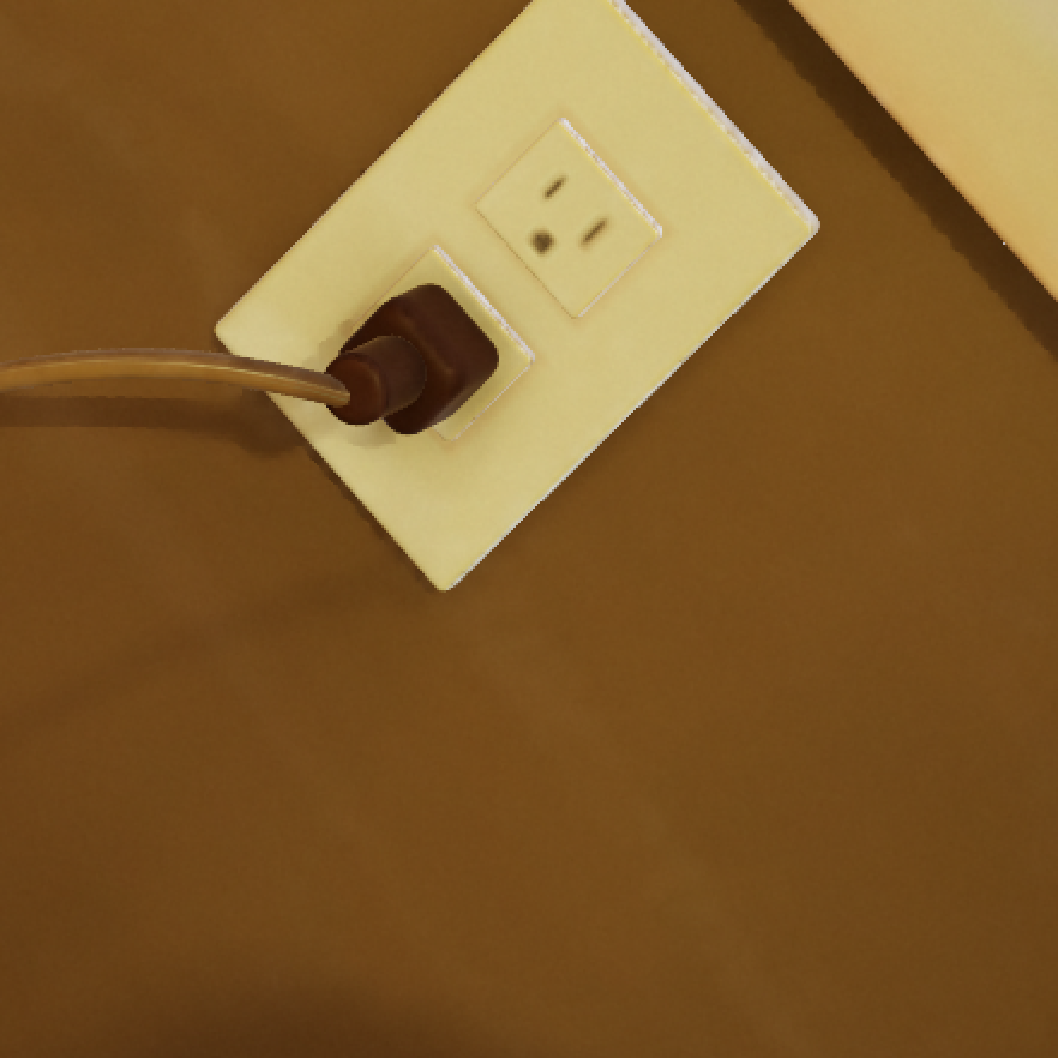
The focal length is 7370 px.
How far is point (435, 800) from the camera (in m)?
1.544
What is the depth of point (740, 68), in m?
1.481
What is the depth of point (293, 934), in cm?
156.5
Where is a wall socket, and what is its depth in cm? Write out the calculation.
Pixel: (634, 190)
Edge pixels: (388, 148), (639, 405)
Size in the image = √((639 - 388)² + (405 - 148)²) = 359 px
True size ≈ 7.4 cm
Distance from the camera = focal length · true size / size in the image = 7370 · 7.4 / 359 = 151.9 cm
